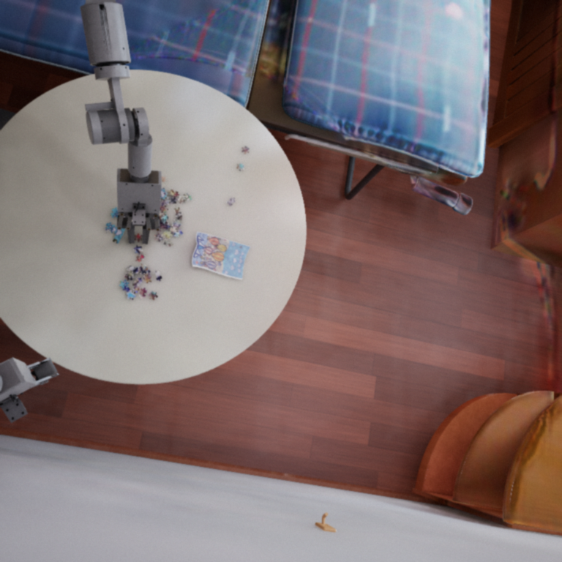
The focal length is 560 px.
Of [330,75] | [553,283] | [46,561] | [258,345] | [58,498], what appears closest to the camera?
[46,561]

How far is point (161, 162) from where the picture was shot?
1398 mm

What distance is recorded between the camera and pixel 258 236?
1.42 metres

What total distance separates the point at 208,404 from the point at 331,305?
0.62 m

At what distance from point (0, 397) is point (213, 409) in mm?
1277

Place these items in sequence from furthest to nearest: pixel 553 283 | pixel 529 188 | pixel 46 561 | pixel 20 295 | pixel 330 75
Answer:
pixel 553 283 > pixel 529 188 > pixel 330 75 > pixel 20 295 > pixel 46 561

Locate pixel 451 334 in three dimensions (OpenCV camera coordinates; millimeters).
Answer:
(720, 226, 2344)

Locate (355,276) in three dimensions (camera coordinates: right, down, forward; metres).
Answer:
(0.306, -0.020, 2.295)

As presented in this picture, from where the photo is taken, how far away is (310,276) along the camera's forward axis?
224.6 cm

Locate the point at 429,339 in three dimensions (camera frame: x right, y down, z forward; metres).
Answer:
(0.616, 0.242, 2.314)

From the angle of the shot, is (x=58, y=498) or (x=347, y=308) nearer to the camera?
(x=58, y=498)

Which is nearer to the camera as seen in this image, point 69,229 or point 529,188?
point 69,229

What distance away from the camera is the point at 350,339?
2.23 metres

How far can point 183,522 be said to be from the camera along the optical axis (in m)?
0.80

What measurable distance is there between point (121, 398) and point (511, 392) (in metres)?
1.59

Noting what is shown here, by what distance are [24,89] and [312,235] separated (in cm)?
124.8

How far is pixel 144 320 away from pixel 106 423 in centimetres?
80.6

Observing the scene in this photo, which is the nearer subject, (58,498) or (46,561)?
(46,561)

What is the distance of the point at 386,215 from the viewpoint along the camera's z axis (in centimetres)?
239.4

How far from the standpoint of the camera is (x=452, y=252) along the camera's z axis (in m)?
2.44

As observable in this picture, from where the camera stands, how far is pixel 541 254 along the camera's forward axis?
244.0 cm

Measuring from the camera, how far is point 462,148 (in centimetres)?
186.4

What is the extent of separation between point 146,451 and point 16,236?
36.33 inches
